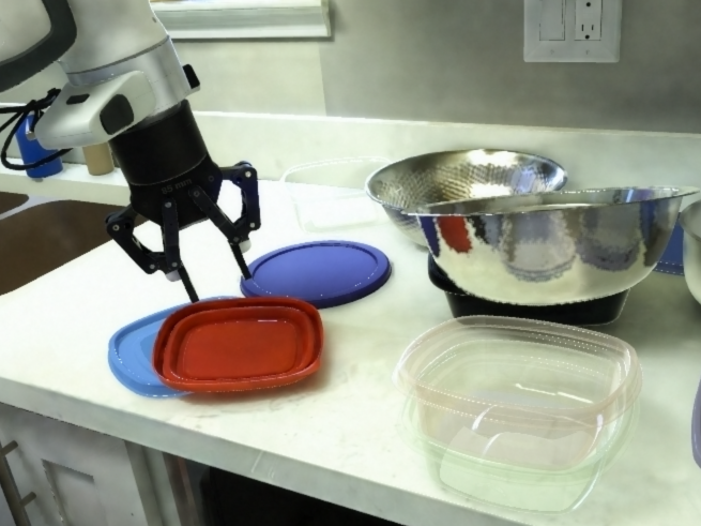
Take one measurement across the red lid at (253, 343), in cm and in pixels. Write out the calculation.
Real size ~ 17.2 cm
Edges: (153, 349), (322, 339)
Size in pixels = sqrt((322 - 153)**2 + (349 - 339)**2) = 169 px
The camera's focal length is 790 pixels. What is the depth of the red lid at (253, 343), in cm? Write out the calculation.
Distance from the camera = focal length * real size / size in pixels = 790 * 17.2 / 169 = 80.4 cm
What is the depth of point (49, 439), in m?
0.885
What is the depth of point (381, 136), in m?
1.216
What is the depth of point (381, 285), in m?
0.948
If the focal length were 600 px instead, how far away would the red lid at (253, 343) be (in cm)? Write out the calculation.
Distance from the camera = focal length * real size / size in pixels = 600 * 17.2 / 169 = 61.1 cm
